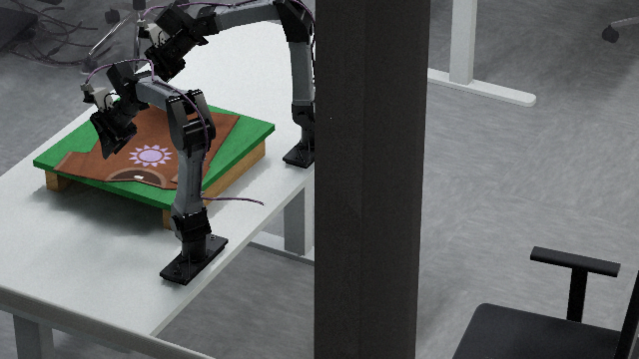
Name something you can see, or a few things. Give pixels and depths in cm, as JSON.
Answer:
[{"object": "board", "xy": [48, 159], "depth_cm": 441.9}]

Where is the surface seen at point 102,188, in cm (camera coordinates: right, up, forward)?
(-56.2, -2.5, 433.2)

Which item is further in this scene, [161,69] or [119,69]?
[161,69]

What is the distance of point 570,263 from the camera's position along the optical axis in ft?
14.214

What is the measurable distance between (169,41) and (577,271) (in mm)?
1254

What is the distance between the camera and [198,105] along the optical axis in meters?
3.947

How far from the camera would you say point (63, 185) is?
4.466m

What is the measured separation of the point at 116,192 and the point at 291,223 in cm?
124.4

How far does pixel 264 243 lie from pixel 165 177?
4.179 feet

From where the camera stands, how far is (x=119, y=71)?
13.683 feet

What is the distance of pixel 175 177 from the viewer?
14.203ft

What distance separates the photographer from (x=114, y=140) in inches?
166.21

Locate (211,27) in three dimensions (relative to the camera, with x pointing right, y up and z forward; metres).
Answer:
(-0.288, 0.405, 4.447)

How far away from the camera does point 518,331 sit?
14.308ft

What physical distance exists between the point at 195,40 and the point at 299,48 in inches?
11.17

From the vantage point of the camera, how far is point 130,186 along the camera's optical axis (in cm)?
430.4

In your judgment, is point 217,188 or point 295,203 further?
point 295,203

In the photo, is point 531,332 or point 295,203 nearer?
point 531,332
